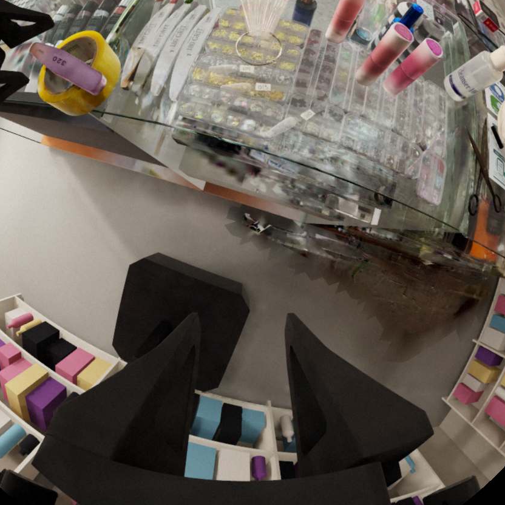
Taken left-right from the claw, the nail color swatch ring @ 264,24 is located 1.0 inches right.
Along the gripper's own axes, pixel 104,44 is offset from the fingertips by 6.3 inches left, 7.5 inches up and 7.2 inches forward.
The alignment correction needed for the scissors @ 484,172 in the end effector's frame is 14.2 inches right and 2.2 inches up.
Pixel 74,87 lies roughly 11.2 inches from the fingertips.
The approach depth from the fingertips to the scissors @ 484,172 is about 6.8 inches.
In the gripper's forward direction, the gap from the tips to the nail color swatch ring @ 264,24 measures 9.3 inches.
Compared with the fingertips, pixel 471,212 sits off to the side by 12.5 inches right.
